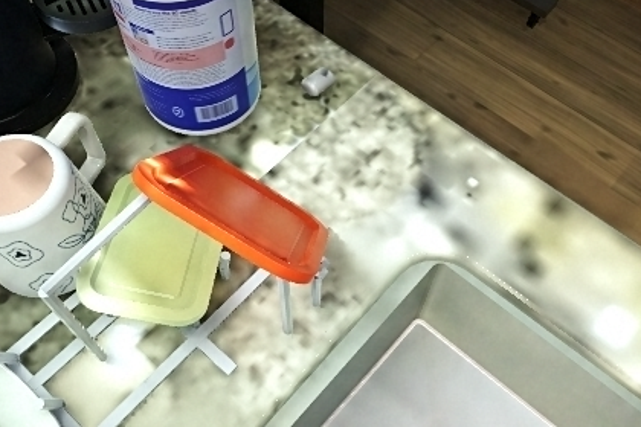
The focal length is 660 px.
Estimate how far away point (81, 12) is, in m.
0.56
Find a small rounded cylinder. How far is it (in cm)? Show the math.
Position in the image: (318, 86)
Opposite edges: (305, 91), (331, 72)
Apparent span = sqrt((331 - 305)**2 + (91 - 72)**2) = 32 px
Actual span ~ 3.0 cm
Distance = focal length * actual span / apparent span = 660 * 3.0 / 32 = 61.9 cm
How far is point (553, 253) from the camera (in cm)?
55.2
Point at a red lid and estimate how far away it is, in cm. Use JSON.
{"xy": [296, 235], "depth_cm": 48.0}
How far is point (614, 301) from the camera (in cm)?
53.3
